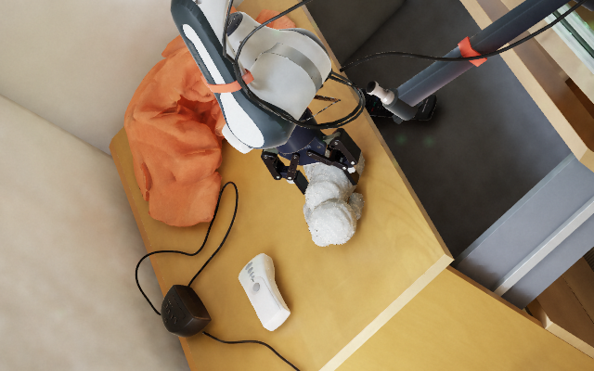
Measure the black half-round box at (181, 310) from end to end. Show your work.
Real size ≈ 7.4 cm
Edge pixels: (163, 323), (200, 299)
Size in pixels = √((200 - 163)² + (323 - 299)²) = 44 px
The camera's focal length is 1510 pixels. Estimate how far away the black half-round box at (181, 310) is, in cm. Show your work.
Depth = focal length × real size / size in pixels = 1510 × 7.4 / 44 = 254.0 cm
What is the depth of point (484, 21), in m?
2.38
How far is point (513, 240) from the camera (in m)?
2.25
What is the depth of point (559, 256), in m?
2.30
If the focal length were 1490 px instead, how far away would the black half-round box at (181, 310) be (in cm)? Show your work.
Depth = focal length × real size / size in pixels = 1490 × 7.4 / 44 = 250.6 cm
